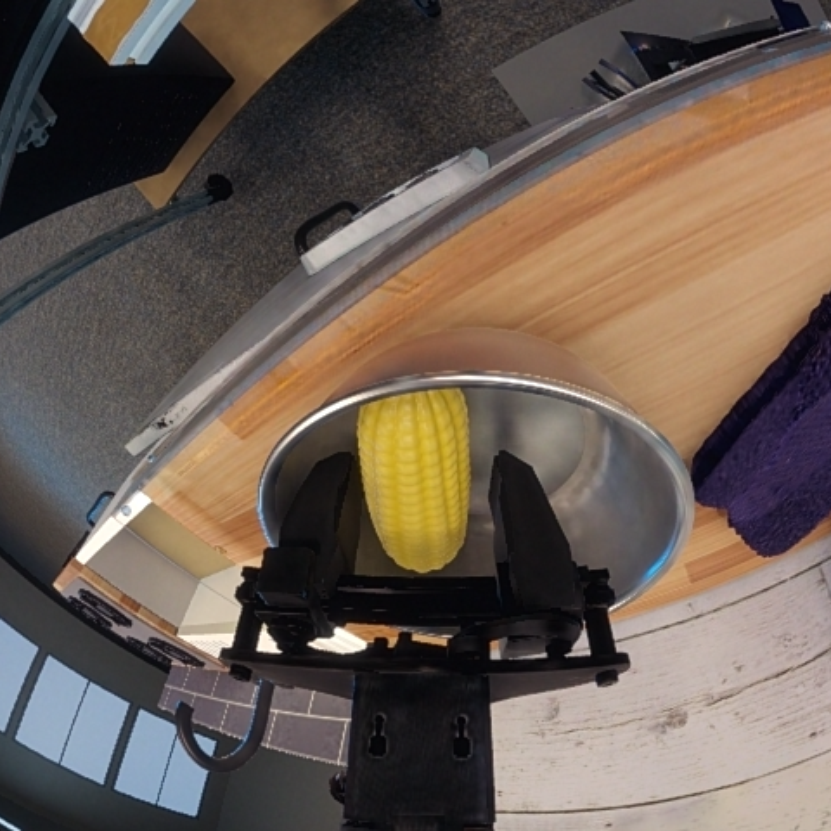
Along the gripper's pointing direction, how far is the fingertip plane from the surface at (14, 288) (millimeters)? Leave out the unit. 152
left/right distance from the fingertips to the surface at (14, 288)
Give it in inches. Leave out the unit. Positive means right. -14.7
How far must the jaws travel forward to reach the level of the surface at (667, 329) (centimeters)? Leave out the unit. 0.8
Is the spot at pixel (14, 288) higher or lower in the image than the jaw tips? Higher.
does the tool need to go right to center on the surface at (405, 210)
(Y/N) N.
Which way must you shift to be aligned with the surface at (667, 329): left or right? right
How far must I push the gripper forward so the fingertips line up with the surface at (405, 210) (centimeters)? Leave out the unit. 11.8
